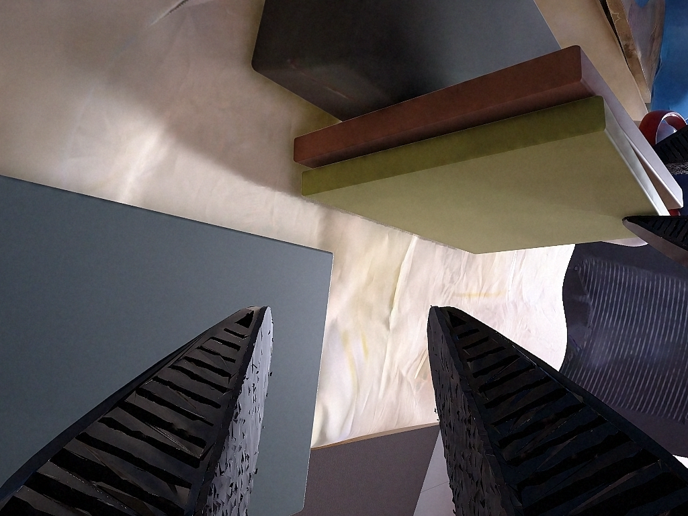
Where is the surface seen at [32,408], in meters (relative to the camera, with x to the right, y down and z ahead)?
(-0.089, 0.043, 0.147)

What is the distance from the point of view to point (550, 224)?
0.30 metres

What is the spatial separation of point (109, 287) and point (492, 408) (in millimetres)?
132

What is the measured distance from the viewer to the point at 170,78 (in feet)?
0.59

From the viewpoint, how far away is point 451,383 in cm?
8.7

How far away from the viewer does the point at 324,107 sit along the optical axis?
0.24 m

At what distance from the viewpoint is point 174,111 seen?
0.611 ft

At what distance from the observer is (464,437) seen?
0.259ft

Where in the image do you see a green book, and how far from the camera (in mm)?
[516,168], 202 mm

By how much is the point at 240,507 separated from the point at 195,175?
14.9 cm

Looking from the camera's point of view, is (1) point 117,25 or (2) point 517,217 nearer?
(1) point 117,25

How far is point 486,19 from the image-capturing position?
9.78 inches

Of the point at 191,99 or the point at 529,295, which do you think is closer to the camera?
the point at 191,99

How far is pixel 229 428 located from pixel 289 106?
0.614 feet

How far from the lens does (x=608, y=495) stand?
0.208 ft

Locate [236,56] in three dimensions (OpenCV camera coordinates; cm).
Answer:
(-4.2, -7.9, 20.2)

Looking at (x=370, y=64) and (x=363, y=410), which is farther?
(x=363, y=410)
